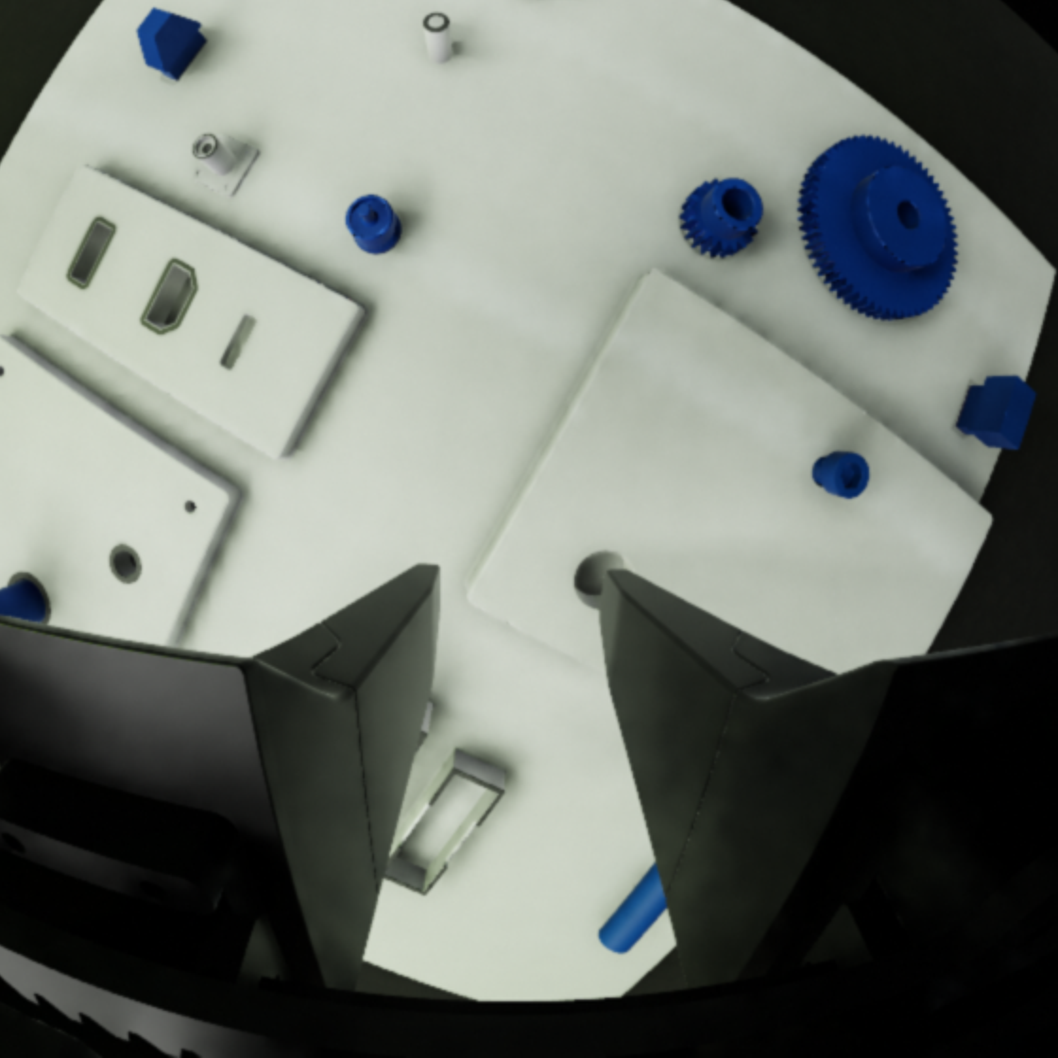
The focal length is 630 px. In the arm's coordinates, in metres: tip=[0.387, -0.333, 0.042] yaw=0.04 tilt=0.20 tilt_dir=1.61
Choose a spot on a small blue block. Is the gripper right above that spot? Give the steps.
Small blue block: at (163, 51)
Going straight down, the gripper lands at: (510, 535)
Offset right in the picture ≈ -0.114 m
Offset up in the picture ≈ 0.147 m
Picture right, in the arm's axes = (cos(yaw), sin(yaw)) = (cos(0.04), sin(0.04)) = (0.999, 0.040)
Picture up, in the arm's axes = (-sin(yaw), cos(yaw)) = (-0.040, 0.999)
Move = offset right × picture right + offset up × picture up = -0.114 × (0.999, 0.040) + 0.147 × (-0.040, 0.999) = (-0.120, 0.142) m
Target = tip + move = (0.387, -0.333) + (-0.120, 0.142) = (0.267, -0.191) m
Distance to move = √((-0.120)² + 0.142²) = 0.186 m
Lined up (within 0.02 m)? 0.186 ≥ 0.02, so no
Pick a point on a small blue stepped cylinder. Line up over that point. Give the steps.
Small blue stepped cylinder: at (380, 223)
Going straight down, the gripper lands at: (510, 535)
Offset right in the picture ≈ -0.039 m
Offset up in the picture ≈ 0.084 m
Picture right, in the arm's axes = (cos(yaw), sin(yaw)) = (cos(0.04), sin(0.04)) = (0.999, 0.040)
Picture up, in the arm's axes = (-sin(yaw), cos(yaw)) = (-0.040, 0.999)
Move = offset right × picture right + offset up × picture up = -0.039 × (0.999, 0.040) + 0.084 × (-0.040, 0.999) = (-0.042, 0.082) m
Target = tip + move = (0.387, -0.333) + (-0.042, 0.082) = (0.345, -0.251) m
Distance to move = √((-0.042)² + 0.082²) = 0.092 m
Already lined up (within 0.02 m)? 0.092 ≥ 0.02, so no
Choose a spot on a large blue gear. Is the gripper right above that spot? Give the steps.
Large blue gear: at (860, 216)
Going straight down, the gripper lands at: (510, 535)
Offset right in the picture ≈ 0.104 m
Offset up in the picture ≈ 0.099 m
Picture right, in the arm's axes = (cos(yaw), sin(yaw)) = (cos(0.04), sin(0.04)) = (0.999, 0.040)
Picture up, in the arm's axes = (-sin(yaw), cos(yaw)) = (-0.040, 0.999)
Move = offset right × picture right + offset up × picture up = 0.104 × (0.999, 0.040) + 0.099 × (-0.040, 0.999) = (0.100, 0.103) m
Target = tip + move = (0.387, -0.333) + (0.100, 0.103) = (0.487, -0.230) m
Distance to move = √(0.100² + 0.103²) = 0.144 m
Lined up (within 0.02 m)? 0.144 ≥ 0.02, so no
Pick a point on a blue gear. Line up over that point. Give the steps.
Blue gear: at (733, 208)
Going straight down, the gripper lands at: (510, 535)
Offset right in the picture ≈ 0.063 m
Offset up in the picture ≈ 0.097 m
Picture right, in the arm's axes = (cos(yaw), sin(yaw)) = (cos(0.04), sin(0.04)) = (0.999, 0.040)
Picture up, in the arm's axes = (-sin(yaw), cos(yaw)) = (-0.040, 0.999)
Move = offset right × picture right + offset up × picture up = 0.063 × (0.999, 0.040) + 0.097 × (-0.040, 0.999) = (0.059, 0.099) m
Target = tip + move = (0.387, -0.333) + (0.059, 0.099) = (0.446, -0.234) m
Distance to move = √(0.059² + 0.099²) = 0.115 m
Already lined up (within 0.02 m)? 0.115 ≥ 0.02, so no
